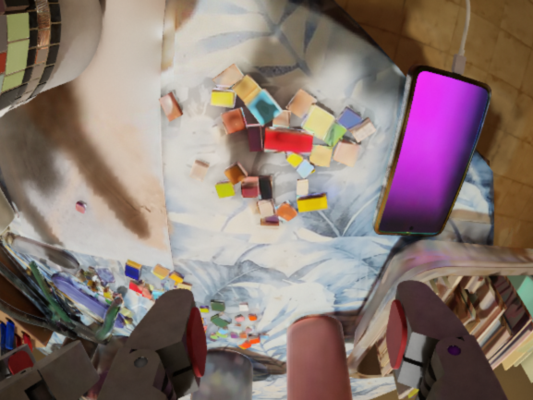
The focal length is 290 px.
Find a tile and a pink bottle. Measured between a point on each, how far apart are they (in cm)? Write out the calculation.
Tile: at (304, 200), depth ≈ 25.5 cm
Pink bottle: at (308, 397), depth ≈ 26.8 cm
Difference across the image ≈ 20.9 cm
Depth difference = 26.8 - 25.5 = 1.3 cm
Straight-line distance = √(difference across the image² + depth difference²) = √(20.9² + 1.3²) = 20.9 cm
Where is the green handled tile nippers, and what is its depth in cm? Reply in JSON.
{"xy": [92, 329], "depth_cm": 37.8}
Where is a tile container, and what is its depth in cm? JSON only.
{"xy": [512, 262], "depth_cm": 24.5}
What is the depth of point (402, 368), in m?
0.114
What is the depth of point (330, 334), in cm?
33.6
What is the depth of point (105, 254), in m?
0.302
